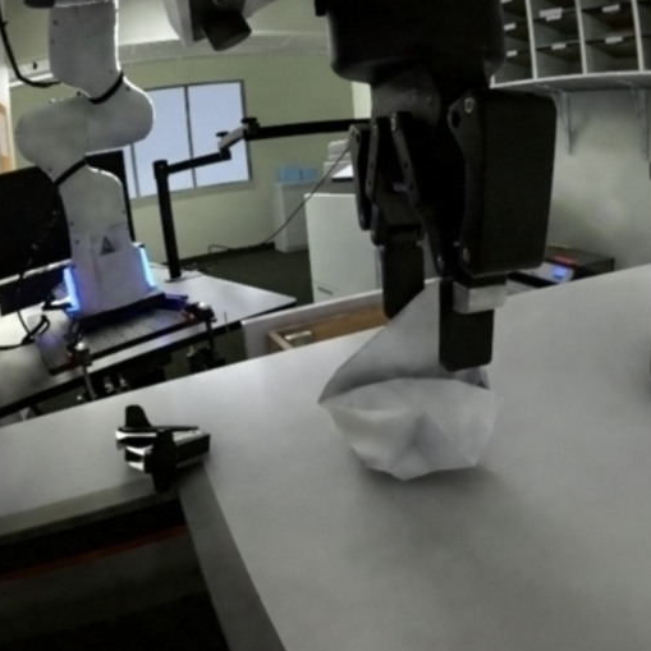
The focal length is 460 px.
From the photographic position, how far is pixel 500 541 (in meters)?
0.177

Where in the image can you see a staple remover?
(177, 447)

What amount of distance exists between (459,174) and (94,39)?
641 mm

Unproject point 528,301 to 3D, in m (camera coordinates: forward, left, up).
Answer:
(0.498, -0.238, 0.031)

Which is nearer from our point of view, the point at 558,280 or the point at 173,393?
the point at 173,393

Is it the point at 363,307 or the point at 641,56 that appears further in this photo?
the point at 641,56

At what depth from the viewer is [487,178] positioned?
12.0 cm

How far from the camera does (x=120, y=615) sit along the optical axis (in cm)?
31.1

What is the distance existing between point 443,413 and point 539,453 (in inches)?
3.30

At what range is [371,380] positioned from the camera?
0.213 m

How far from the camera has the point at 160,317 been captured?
0.779 meters

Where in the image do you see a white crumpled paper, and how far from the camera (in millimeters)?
[406,408], 197 millimeters

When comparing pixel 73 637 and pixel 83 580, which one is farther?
pixel 83 580

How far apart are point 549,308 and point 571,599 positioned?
384mm

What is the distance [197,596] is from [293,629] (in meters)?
0.250

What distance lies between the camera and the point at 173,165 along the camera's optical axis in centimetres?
100.3

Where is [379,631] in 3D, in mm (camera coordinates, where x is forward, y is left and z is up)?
(142, -19, -113)

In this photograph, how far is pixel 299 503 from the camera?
0.714 ft

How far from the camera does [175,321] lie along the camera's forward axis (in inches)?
29.41
